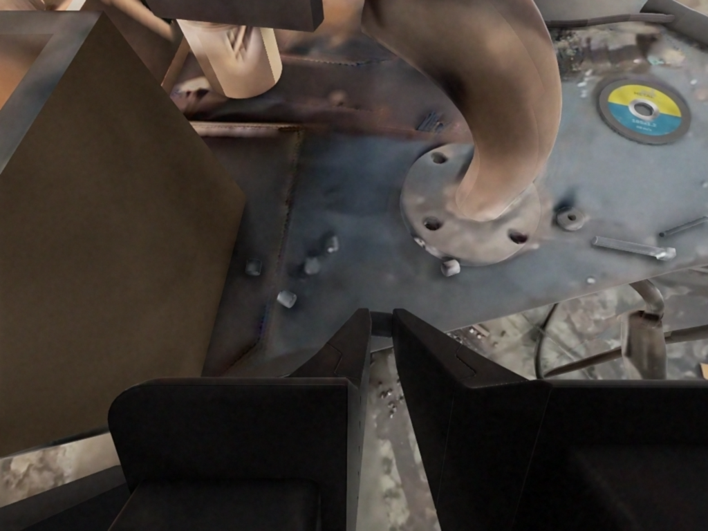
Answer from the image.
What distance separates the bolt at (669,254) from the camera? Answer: Approximately 19.2 cm.
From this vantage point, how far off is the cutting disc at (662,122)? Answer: Approximately 24.1 cm.
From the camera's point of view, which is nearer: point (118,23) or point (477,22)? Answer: Point (477,22).
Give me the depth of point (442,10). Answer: Approximately 8.3 cm.
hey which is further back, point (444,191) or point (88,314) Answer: Point (444,191).
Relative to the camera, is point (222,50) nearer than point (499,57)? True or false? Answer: False.
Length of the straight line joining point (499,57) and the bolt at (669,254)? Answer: Approximately 20.2 cm.
